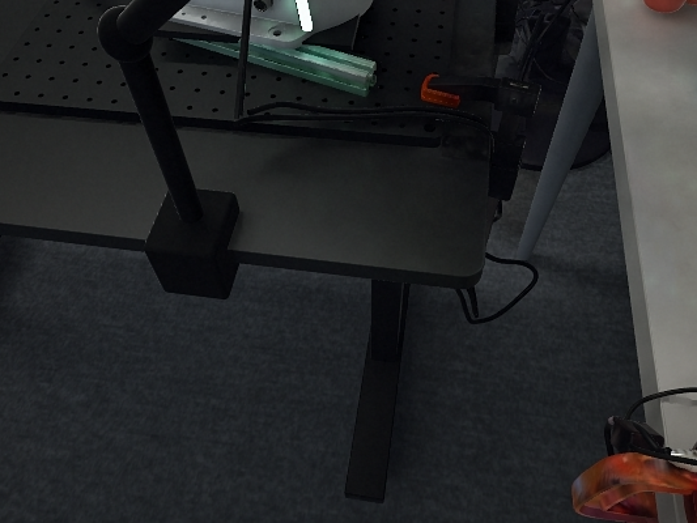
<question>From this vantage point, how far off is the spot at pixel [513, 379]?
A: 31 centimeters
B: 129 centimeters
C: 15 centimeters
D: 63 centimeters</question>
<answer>B</answer>
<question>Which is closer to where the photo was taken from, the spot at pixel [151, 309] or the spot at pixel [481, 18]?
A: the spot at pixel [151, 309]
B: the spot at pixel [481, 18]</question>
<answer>B</answer>
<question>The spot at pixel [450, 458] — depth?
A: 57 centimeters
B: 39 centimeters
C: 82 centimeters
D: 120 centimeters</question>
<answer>D</answer>
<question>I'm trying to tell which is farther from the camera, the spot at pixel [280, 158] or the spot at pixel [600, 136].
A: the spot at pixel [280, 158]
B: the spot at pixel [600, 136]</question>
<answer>B</answer>
